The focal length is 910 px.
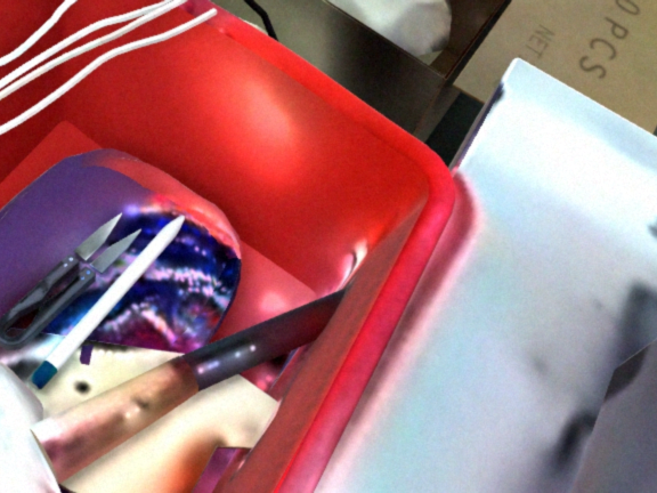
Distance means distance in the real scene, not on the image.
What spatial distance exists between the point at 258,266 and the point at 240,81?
0.13m

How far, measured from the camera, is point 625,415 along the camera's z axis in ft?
1.34

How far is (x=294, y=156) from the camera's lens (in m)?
0.55

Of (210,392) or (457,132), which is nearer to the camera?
(210,392)

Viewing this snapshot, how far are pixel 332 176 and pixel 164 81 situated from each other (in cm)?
12.3

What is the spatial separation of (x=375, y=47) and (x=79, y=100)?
0.57 m

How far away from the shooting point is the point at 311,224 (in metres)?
0.58

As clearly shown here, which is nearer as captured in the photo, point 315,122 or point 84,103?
point 315,122

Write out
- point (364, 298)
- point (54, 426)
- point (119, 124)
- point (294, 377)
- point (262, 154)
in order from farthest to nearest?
point (119, 124), point (262, 154), point (294, 377), point (364, 298), point (54, 426)

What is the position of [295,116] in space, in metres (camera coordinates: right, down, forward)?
(-0.019, -0.076, 0.535)

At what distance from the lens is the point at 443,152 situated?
1505 millimetres

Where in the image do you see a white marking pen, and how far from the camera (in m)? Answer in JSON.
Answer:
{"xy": [161, 244], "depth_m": 0.549}

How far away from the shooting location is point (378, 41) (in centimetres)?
110.3

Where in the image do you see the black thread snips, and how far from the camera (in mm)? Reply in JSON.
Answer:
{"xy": [39, 292], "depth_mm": 513}

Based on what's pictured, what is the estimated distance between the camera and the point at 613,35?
3.943 feet

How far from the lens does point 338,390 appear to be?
0.44m

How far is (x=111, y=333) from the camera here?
525mm

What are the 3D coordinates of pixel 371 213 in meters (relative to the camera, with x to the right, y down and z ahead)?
(0.026, -0.020, 0.551)

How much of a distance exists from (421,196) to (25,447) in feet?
0.82
